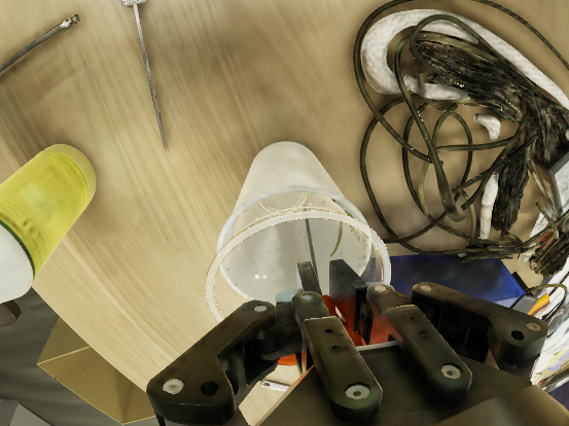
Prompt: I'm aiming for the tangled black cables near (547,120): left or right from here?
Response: right

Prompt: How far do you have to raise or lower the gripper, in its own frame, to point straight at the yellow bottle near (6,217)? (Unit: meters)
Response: up: 0.032 m

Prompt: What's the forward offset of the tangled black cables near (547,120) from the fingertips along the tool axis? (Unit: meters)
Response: 0.062 m

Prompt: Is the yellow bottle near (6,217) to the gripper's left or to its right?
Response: left

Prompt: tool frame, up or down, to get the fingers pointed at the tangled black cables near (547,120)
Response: up

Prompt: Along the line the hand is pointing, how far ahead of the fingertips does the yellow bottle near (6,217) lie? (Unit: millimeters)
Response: 17 mm

